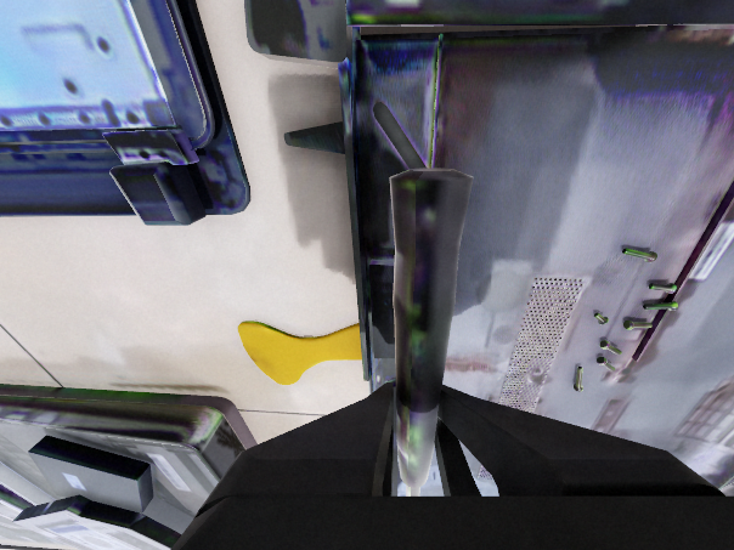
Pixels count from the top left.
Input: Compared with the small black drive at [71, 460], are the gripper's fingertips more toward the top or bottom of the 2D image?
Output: The gripper's fingertips are closer to the top edge than the small black drive at [71, 460].
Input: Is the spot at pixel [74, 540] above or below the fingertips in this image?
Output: In the image, the spot at pixel [74, 540] is below the fingertips.
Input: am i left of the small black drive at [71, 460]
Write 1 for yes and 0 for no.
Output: 0
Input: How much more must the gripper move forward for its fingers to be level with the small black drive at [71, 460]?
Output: The small black drive at [71, 460] is 2.4 inches ahead.
